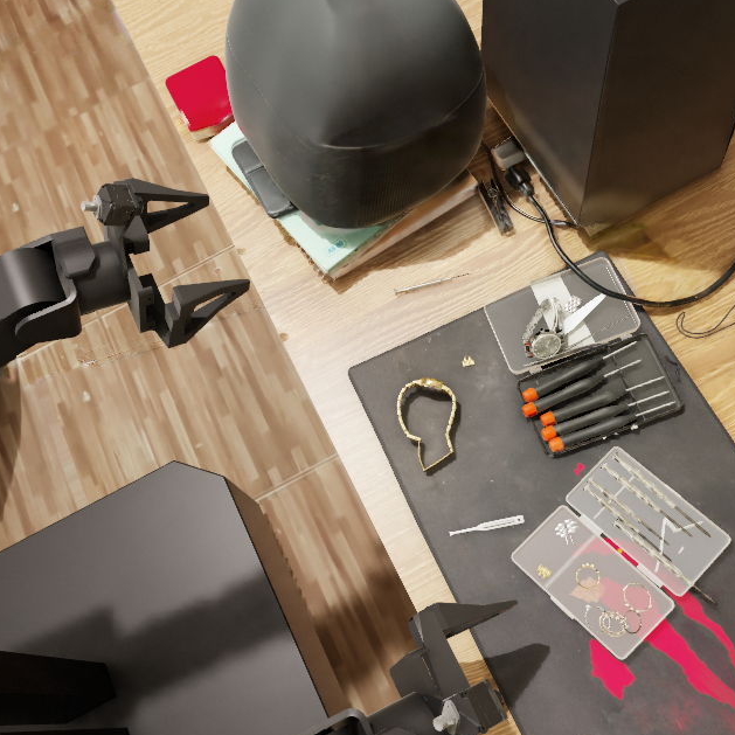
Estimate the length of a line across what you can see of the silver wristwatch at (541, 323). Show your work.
Physical span ≈ 5.2 cm
Endpoints: (541, 302), (543, 358)
Span in the image = √((543 − 541)² + (358 − 302)²) = 56 px
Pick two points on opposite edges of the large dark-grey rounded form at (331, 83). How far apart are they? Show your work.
Physical span ≈ 23.0 cm
Endpoints: (246, 139), (457, 2)
Span in the image = √((457 − 246)² + (139 − 2)²) = 252 px
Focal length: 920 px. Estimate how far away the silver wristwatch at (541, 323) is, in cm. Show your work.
Depth = focal length × physical span ÷ span in the image = 920 × 5.2 ÷ 56 = 85.4 cm
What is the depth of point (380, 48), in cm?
72.0
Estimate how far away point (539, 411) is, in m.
0.80
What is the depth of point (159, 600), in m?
1.34
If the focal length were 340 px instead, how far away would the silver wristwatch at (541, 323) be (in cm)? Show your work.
Depth = focal length × physical span ÷ span in the image = 340 × 5.2 ÷ 56 = 31.6 cm
